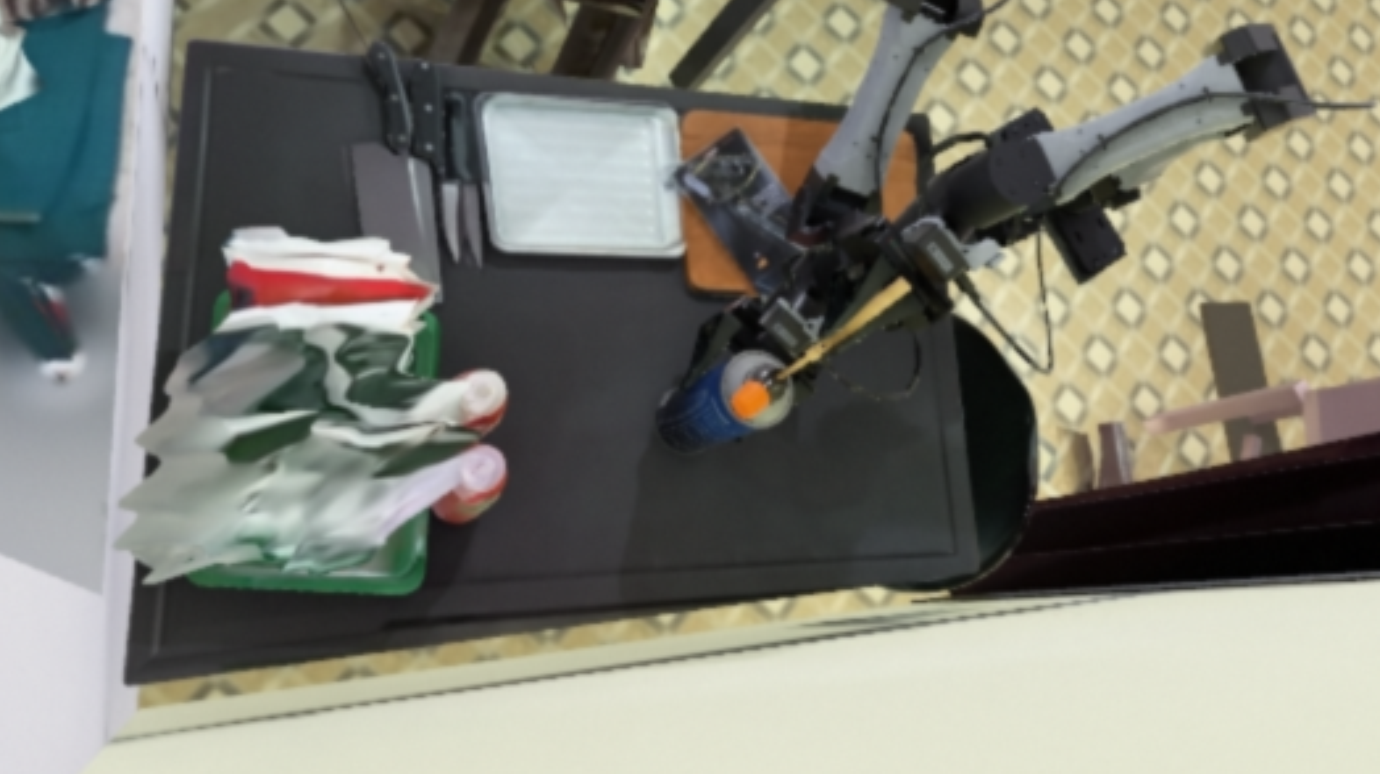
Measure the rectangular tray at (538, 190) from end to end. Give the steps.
True span ≈ 19.9 cm
Edges: (481, 175), (668, 175)
Span in pixels = 668 - 481 = 187 px
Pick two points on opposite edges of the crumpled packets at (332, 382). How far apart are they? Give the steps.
True span ≈ 27.3 cm
Edges: (252, 563), (391, 250)
Span in pixels = sqrt((391 - 252)^2 + (563 - 250)^2) = 342 px
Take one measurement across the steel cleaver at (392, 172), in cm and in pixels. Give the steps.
True span ≈ 6.9 cm
Edges: (356, 177), (429, 168)
Span in pixels = sqrt((429 - 356)^2 + (177 - 168)^2) = 74 px
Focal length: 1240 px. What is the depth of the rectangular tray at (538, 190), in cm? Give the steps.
Depth = focal length * true span / span in pixels = 1240 * 19.9 / 187 = 132.0 cm
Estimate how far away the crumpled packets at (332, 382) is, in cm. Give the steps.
Depth = focal length * true span / span in pixels = 1240 * 27.3 / 342 = 99.0 cm
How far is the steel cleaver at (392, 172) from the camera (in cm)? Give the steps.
Depth = focal length * true span / span in pixels = 1240 * 6.9 / 74 = 115.6 cm
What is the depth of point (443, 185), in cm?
119.7
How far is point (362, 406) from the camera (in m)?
1.030
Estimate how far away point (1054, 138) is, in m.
1.083
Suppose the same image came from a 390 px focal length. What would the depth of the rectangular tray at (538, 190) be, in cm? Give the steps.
Depth = focal length * true span / span in pixels = 390 * 19.9 / 187 = 41.5 cm
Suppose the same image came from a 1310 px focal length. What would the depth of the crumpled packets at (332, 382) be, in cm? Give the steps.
Depth = focal length * true span / span in pixels = 1310 * 27.3 / 342 = 104.6 cm
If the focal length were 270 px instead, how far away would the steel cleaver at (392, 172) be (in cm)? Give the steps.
Depth = focal length * true span / span in pixels = 270 * 6.9 / 74 = 25.2 cm
